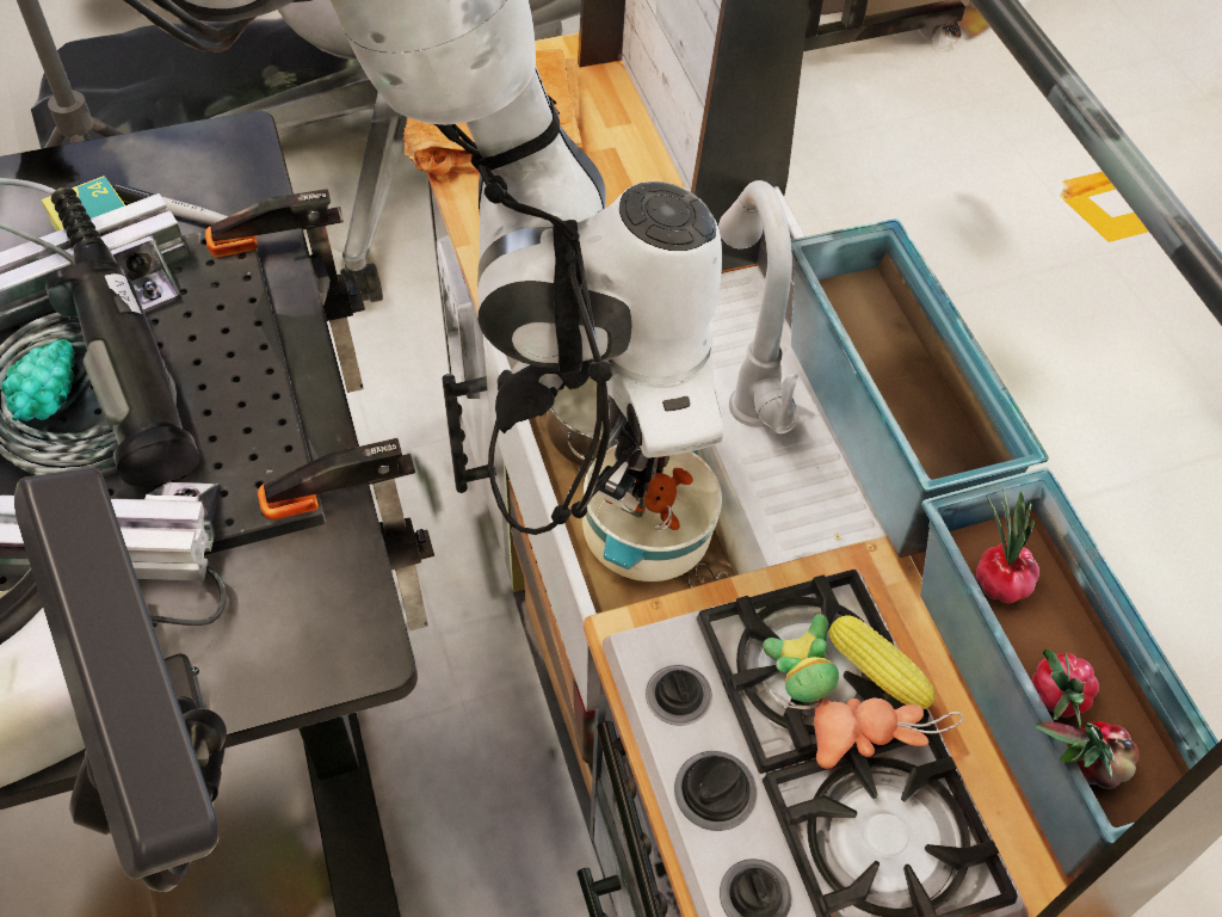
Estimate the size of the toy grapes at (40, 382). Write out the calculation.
Physical size ≈ 5.0 cm
Edges: (4, 393), (73, 373)
Apparent size = √((73 - 4)² + (393 - 373)²) = 72 px
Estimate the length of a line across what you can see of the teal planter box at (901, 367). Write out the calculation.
Physical size ≈ 14.5 cm
Edges: (825, 415), (968, 327)
Apparent size = √((968 - 825)² + (415 - 327)²) = 168 px
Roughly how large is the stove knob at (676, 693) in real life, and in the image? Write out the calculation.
Physical size ≈ 3.6 cm
Edges: (658, 703), (700, 682)
Apparent size = √((700 - 658)² + (703 - 682)²) = 47 px
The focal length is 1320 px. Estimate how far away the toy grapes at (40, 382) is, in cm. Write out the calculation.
Distance from the camera = focal length · physical size / apparent size = 1320 · 5.0 / 72 = 91.7 cm
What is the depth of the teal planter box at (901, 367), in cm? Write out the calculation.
Distance from the camera = focal length · physical size / apparent size = 1320 · 14.5 / 168 = 113.9 cm
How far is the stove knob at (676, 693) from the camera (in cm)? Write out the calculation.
Distance from the camera = focal length · physical size / apparent size = 1320 · 3.6 / 47 = 101.1 cm
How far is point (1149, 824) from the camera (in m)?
0.709
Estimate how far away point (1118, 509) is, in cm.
183.6
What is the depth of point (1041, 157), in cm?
226.1
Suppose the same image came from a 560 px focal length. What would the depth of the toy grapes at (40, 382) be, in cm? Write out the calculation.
Distance from the camera = focal length · physical size / apparent size = 560 · 5.0 / 72 = 38.9 cm
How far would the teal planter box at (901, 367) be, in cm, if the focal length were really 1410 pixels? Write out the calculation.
Distance from the camera = focal length · physical size / apparent size = 1410 · 14.5 / 168 = 121.7 cm
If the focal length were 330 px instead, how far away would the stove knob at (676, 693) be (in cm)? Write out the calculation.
Distance from the camera = focal length · physical size / apparent size = 330 · 3.6 / 47 = 25.3 cm
